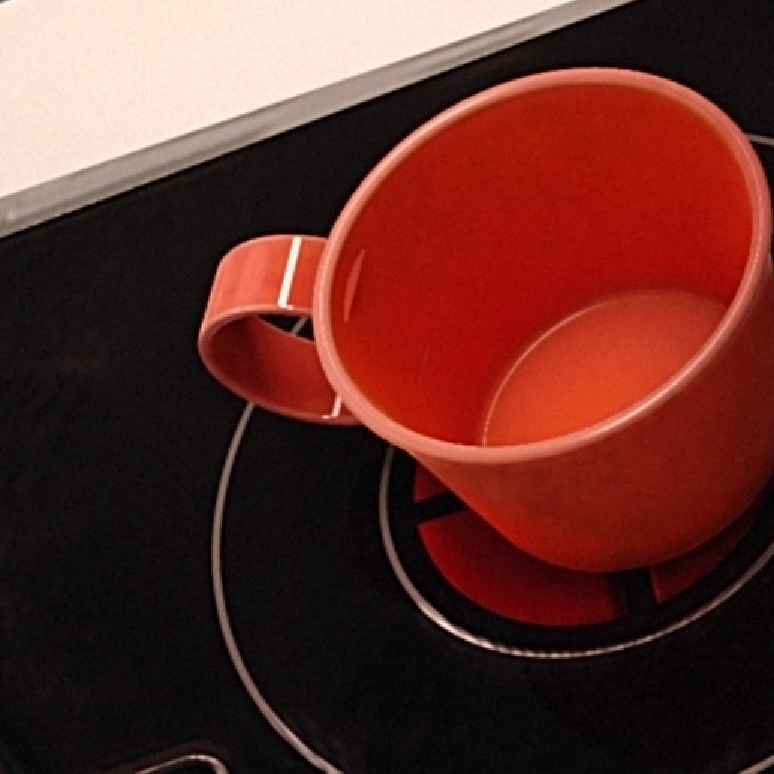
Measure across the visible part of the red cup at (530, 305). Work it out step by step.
Actual size: about 5.9 cm
Edges: (437, 477), (655, 76)
Size in the image = sqrt((655 - 437)^2 + (477 - 76)^2) = 456 px
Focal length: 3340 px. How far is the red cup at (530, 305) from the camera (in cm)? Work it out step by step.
Distance = focal length * actual size / size in the image = 3340 * 5.9 / 456 = 43.2 cm
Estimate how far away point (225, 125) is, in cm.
49.5
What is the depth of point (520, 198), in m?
0.44
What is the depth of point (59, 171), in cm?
50.8
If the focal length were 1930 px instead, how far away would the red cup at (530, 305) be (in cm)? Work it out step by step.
Distance = focal length * actual size / size in the image = 1930 * 5.9 / 456 = 25.0 cm
